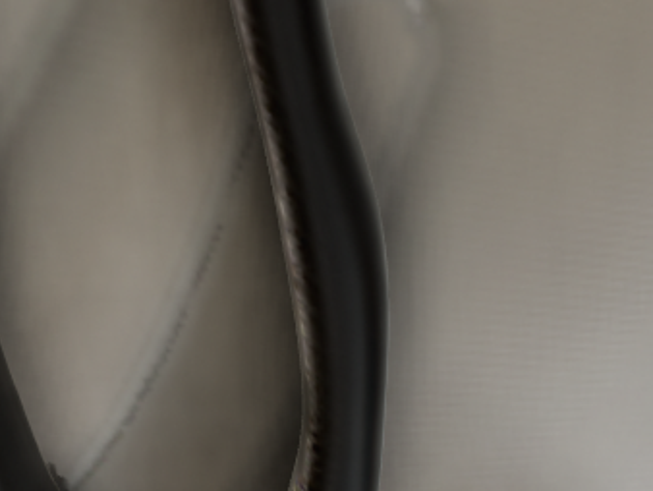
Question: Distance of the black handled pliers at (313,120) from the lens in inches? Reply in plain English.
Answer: The black handled pliers at (313,120) sits 4.8 in from the camera.

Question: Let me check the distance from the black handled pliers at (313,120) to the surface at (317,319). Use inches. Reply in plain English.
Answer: In the real scene, the black handled pliers at (313,120) and the surface at (317,319) are separated by 0.8 in, point to point.

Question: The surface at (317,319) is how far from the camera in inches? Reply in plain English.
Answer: From the viewpoint of this photo, the surface at (317,319) is 5.2 in away.

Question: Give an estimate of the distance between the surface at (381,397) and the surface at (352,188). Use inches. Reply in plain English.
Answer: The estimated distance from the surface at (352,188) to the surface at (381,397) is 0.9 in.

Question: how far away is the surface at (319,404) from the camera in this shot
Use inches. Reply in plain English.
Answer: From the lens, the surface at (319,404) is about 5.4 in away.

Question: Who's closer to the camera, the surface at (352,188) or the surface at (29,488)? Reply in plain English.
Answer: Of the surface at (352,188) and the surface at (29,488), the lower depth value goes to the surface at (352,188).

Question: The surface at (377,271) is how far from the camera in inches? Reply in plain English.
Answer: From the viewpoint of this photo, the surface at (377,271) is 5.2 in away.

